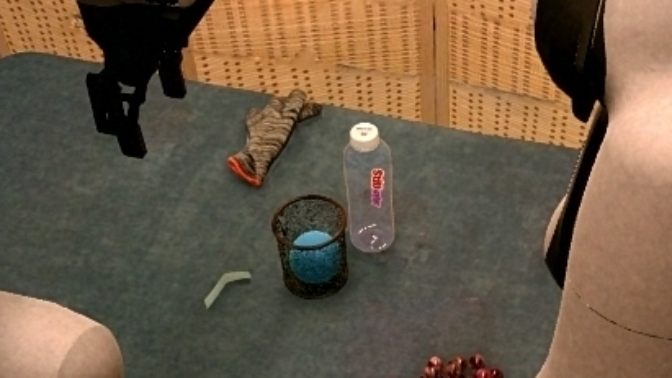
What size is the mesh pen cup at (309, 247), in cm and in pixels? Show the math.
Physical size ≈ 12.5 cm
Endpoints: (308, 194), (311, 299)
Size in pixels = √((311 - 308)² + (299 - 194)²) = 105 px
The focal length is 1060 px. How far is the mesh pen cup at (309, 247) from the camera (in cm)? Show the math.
Depth = focal length × physical size / size in pixels = 1060 × 12.5 / 105 = 126.2 cm
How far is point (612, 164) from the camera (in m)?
0.535
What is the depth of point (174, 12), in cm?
88.3
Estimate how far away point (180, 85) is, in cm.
105.3
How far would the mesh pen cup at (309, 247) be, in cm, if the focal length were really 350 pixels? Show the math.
Depth = focal length × physical size / size in pixels = 350 × 12.5 / 105 = 41.7 cm
